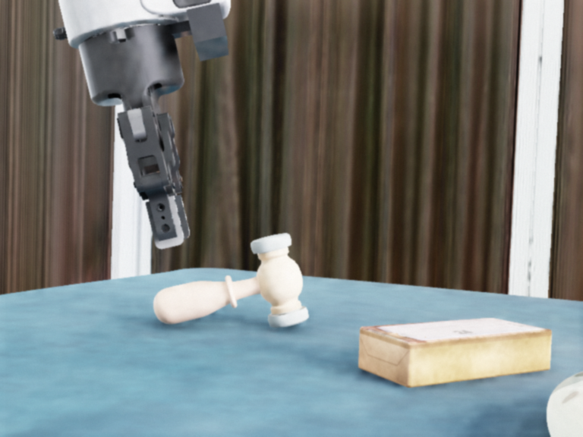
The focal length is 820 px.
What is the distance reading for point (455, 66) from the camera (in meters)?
1.048

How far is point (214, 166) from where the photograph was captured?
112.2 centimetres

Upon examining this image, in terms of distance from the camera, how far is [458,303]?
833mm

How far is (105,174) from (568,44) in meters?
0.636

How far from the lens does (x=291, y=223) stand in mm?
1103

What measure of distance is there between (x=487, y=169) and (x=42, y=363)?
68.5 centimetres

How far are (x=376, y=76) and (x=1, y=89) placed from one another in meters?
0.621

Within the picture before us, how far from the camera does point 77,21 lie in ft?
2.015

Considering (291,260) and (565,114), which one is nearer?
(291,260)

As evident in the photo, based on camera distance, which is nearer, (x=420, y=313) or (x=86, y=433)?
(x=86, y=433)

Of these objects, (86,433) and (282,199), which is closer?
(86,433)

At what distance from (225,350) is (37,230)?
0.761 m

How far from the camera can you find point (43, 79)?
123.2 centimetres

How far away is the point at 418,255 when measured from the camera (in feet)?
3.499

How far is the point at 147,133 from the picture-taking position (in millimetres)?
587

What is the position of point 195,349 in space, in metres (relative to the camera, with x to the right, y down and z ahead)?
(-0.067, 0.092, 0.572)

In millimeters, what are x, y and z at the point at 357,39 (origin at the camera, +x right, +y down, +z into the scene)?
(87, -236, 1074)
